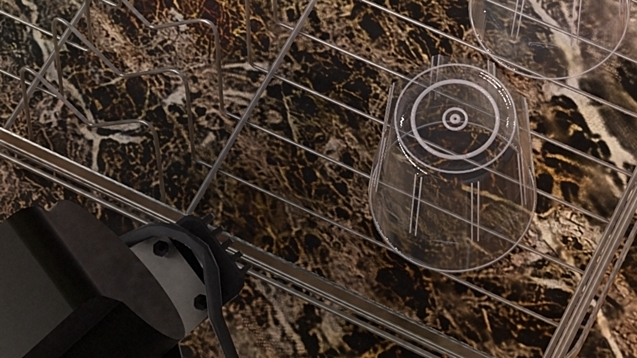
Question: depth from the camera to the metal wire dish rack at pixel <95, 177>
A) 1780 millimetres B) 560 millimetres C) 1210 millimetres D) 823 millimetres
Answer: D) 823 millimetres

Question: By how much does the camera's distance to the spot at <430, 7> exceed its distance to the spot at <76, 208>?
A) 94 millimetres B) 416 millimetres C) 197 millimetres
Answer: B) 416 millimetres

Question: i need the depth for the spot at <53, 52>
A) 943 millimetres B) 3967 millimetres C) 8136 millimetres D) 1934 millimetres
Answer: A) 943 millimetres

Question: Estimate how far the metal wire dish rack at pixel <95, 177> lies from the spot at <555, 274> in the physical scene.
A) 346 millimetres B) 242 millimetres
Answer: B) 242 millimetres

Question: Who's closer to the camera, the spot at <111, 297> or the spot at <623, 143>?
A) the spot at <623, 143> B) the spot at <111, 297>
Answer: B) the spot at <111, 297>

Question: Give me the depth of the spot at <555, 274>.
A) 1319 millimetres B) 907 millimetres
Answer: B) 907 millimetres

